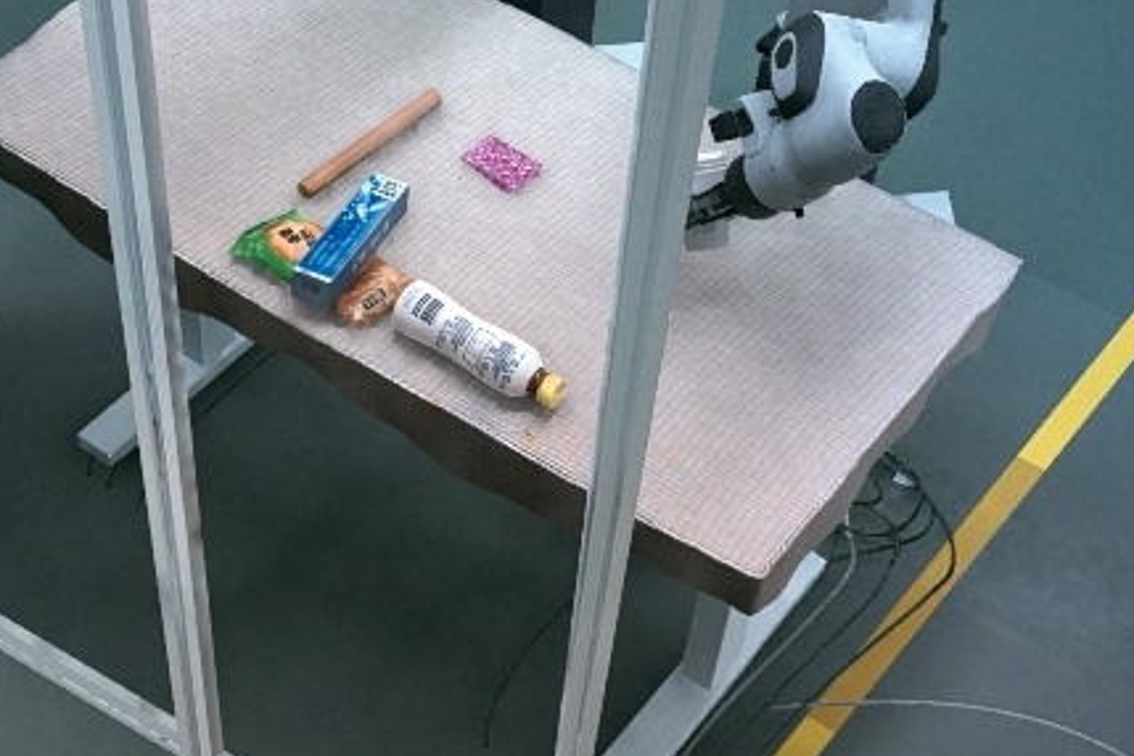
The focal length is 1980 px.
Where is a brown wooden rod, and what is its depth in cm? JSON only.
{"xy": [337, 167], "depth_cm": 242.1}
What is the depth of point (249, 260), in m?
2.349
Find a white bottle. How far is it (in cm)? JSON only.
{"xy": [490, 363], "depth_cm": 218.6}
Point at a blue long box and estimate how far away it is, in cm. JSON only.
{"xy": [318, 281], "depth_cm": 224.3}
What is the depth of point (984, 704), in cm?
276.3
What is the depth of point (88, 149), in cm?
246.7
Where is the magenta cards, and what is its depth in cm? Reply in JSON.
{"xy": [519, 167], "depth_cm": 245.0}
